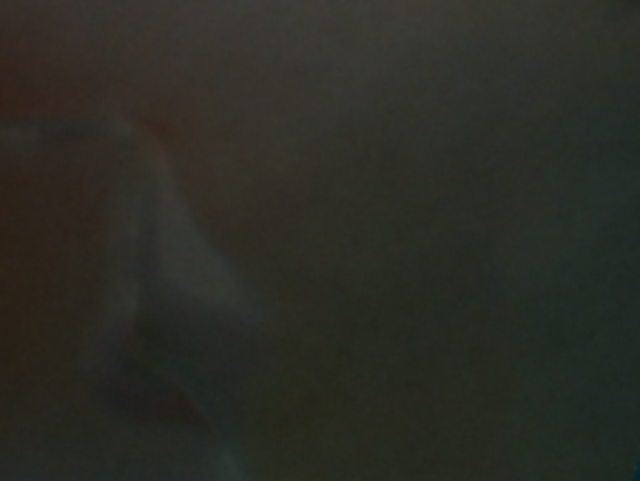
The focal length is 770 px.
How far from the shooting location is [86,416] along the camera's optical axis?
1.379ft

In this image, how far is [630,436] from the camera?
0.396 m

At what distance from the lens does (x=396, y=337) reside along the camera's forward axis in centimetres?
40.2

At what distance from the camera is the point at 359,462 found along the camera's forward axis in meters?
0.410

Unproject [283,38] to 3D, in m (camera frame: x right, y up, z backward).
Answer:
(-0.019, 0.102, -0.393)

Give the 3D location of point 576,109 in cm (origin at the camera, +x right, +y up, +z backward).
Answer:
(12.6, 6.4, -38.4)

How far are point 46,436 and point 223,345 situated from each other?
0.114 metres

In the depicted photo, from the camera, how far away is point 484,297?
396mm

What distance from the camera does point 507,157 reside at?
389 mm

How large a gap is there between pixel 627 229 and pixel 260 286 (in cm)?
18.8

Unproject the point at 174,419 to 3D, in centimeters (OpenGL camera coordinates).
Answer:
(-7.9, -9.8, -41.6)

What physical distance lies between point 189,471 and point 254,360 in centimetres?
7.3

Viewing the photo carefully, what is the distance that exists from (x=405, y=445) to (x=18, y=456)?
21.5cm

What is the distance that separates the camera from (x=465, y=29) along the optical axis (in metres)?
0.385

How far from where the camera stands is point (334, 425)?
1.341 feet

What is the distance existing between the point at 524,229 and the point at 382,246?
7.2 centimetres

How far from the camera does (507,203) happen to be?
391mm
